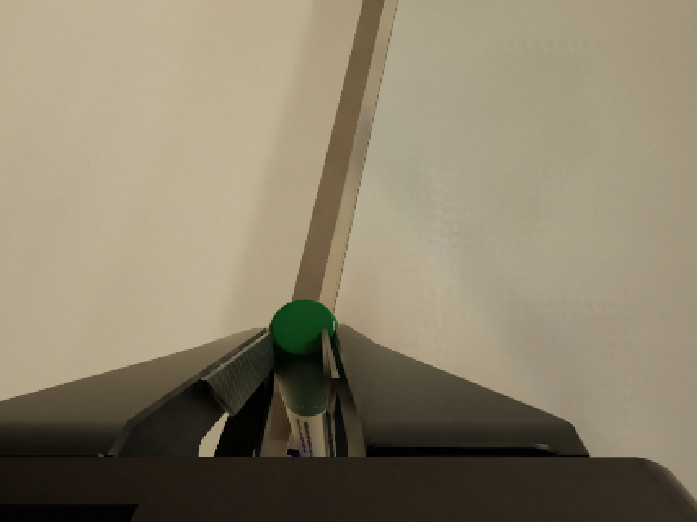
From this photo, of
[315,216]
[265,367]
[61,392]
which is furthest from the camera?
[315,216]

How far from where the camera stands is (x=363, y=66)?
228mm

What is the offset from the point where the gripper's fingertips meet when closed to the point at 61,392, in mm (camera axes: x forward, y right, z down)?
(-66, -23, -9)

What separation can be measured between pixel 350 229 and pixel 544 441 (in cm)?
22.2

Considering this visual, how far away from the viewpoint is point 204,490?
3.7 centimetres

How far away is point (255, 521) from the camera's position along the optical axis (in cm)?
3.4

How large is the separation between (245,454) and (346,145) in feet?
0.489

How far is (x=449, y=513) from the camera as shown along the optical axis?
35mm

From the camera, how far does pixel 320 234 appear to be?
0.200 m

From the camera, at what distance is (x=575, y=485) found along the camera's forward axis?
3.8cm

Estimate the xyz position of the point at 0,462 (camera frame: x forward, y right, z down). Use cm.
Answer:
(3.9, -3.0, 1.7)

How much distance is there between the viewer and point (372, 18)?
239mm

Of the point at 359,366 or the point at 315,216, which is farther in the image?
the point at 315,216

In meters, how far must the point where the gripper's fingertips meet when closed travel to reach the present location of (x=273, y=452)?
0.068

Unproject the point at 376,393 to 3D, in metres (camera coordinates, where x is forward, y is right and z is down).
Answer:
(0.055, 0.003, 0.016)

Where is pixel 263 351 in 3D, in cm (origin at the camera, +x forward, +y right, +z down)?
(9.5, -1.7, 1.9)

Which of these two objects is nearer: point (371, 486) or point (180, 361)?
point (371, 486)

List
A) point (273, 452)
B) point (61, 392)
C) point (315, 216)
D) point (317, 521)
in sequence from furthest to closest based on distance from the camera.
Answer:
point (315, 216), point (273, 452), point (61, 392), point (317, 521)

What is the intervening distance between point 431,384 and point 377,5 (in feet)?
0.766

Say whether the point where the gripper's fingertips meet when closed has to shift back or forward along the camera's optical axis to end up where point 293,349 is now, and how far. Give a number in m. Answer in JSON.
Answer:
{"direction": "back", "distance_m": 0.018}

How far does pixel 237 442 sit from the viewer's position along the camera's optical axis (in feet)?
0.327

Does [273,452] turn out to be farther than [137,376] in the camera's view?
Yes

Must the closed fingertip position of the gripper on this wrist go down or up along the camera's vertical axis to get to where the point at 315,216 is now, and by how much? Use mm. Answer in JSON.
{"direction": "up", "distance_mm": 44}

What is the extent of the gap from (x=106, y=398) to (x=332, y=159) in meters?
0.174

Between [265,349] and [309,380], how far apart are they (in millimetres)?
19

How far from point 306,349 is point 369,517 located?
0.229ft

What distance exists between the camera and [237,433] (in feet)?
0.332
